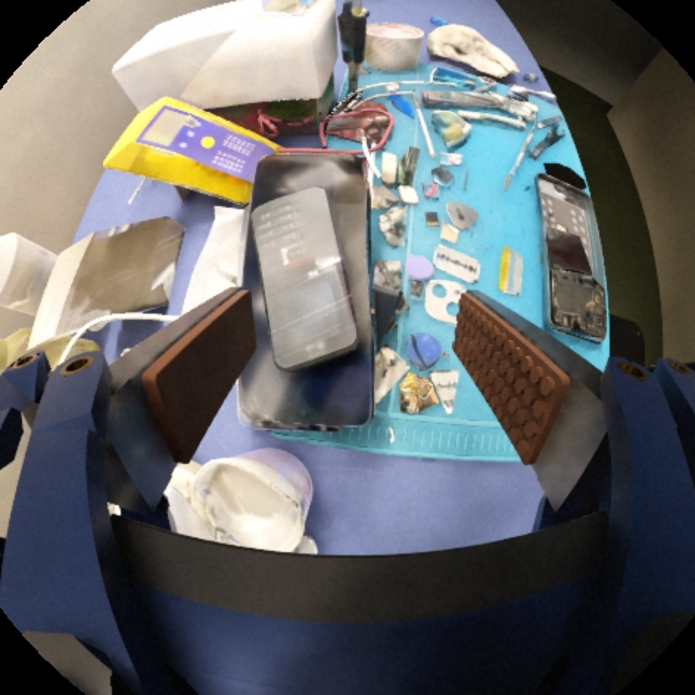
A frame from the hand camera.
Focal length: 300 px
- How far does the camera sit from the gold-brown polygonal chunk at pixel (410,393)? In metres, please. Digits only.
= 0.214
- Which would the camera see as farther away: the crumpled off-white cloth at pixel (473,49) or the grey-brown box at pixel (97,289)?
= crumpled off-white cloth
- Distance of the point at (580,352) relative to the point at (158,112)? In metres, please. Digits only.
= 0.414
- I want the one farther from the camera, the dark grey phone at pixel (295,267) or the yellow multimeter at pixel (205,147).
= yellow multimeter
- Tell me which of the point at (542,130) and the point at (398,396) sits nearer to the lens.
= point at (398,396)
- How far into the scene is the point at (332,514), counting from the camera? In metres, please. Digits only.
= 0.212
